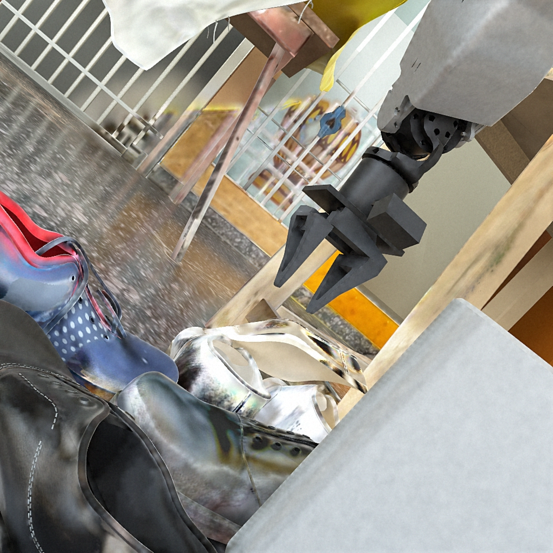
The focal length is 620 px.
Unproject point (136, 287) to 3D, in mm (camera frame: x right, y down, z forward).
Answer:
(-185, 14, 818)

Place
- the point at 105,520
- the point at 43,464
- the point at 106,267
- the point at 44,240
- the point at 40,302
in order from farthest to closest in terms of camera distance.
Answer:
the point at 106,267 → the point at 44,240 → the point at 40,302 → the point at 43,464 → the point at 105,520

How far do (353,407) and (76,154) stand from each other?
3.577 ft

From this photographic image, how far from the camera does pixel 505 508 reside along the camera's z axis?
251mm

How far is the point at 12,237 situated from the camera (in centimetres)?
43.6

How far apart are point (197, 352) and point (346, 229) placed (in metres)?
0.179

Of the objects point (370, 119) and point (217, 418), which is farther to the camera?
point (370, 119)

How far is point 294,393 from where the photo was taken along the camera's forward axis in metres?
0.630

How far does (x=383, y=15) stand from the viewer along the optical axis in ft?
5.833

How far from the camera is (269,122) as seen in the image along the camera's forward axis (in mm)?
1813

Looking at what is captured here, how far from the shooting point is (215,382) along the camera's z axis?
0.538 m

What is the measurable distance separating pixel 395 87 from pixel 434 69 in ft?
0.216

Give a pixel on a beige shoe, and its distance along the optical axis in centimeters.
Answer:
(277, 336), 57.3 centimeters

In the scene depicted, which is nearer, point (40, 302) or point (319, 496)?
point (319, 496)

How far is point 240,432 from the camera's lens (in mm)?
466

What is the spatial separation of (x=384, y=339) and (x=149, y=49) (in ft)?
3.851

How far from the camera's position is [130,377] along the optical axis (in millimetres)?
498

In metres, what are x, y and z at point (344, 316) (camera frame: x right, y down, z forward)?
(0.205, 0.122, 1.875)
